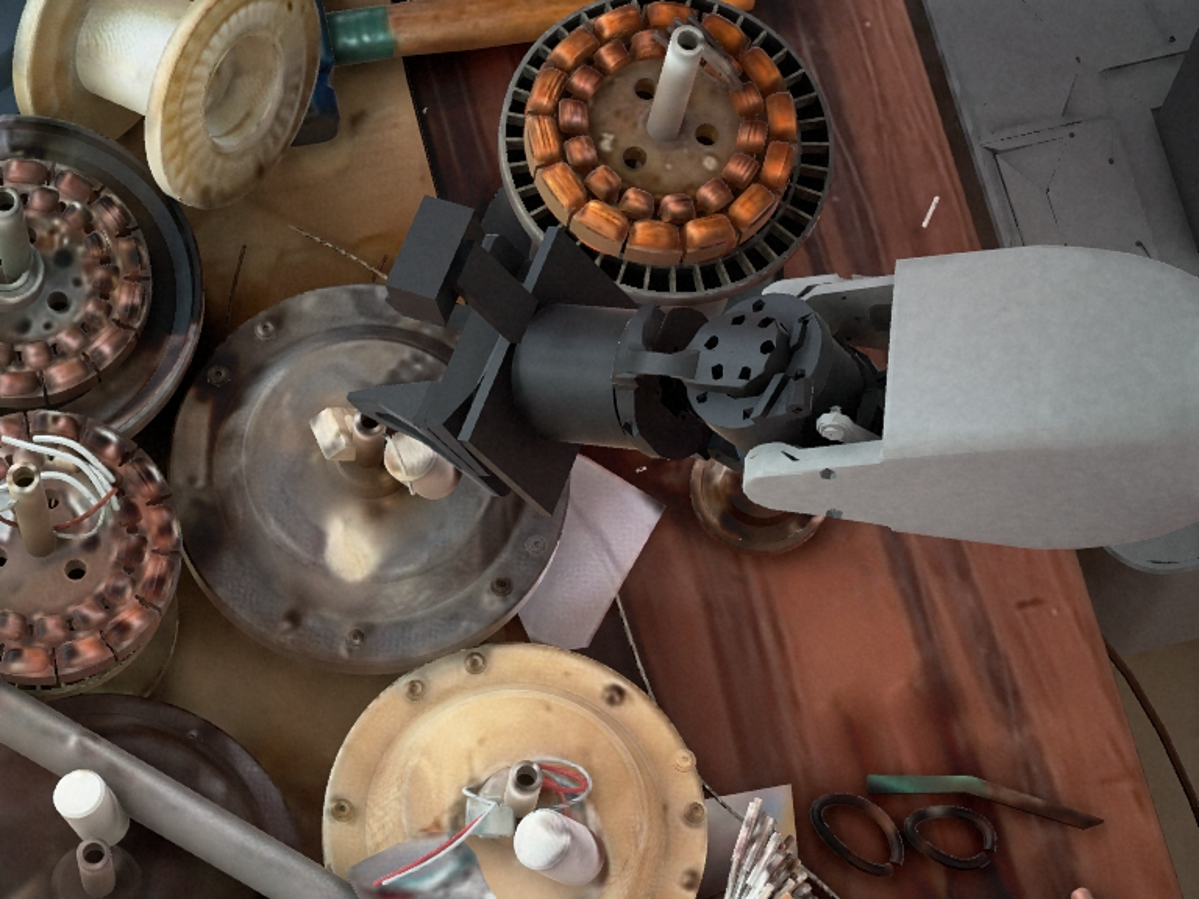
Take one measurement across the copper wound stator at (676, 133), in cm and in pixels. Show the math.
Actual size ≈ 12.6 cm
Edge pixels: (524, 133), (797, 133)
Apparent size = 797 − 524 = 273 px
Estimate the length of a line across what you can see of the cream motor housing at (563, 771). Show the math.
Actual size ≈ 17.2 cm
Edge pixels: (330, 771), (697, 771)
Apparent size = 697 − 330 = 367 px
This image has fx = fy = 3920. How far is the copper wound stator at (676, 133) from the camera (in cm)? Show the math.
Distance from the camera = focal length × actual size ÷ apparent size = 3920 × 12.6 ÷ 273 = 180.9 cm
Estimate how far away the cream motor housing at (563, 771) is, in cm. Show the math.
Distance from the camera = focal length × actual size ÷ apparent size = 3920 × 17.2 ÷ 367 = 183.7 cm
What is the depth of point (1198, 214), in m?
2.528
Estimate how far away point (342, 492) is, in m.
1.843
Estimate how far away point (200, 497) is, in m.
1.857
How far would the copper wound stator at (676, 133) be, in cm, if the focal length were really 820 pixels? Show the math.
Distance from the camera = focal length × actual size ÷ apparent size = 820 × 12.6 ÷ 273 = 37.8 cm
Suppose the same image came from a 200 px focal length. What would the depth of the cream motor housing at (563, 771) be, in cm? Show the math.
Distance from the camera = focal length × actual size ÷ apparent size = 200 × 17.2 ÷ 367 = 9.4 cm
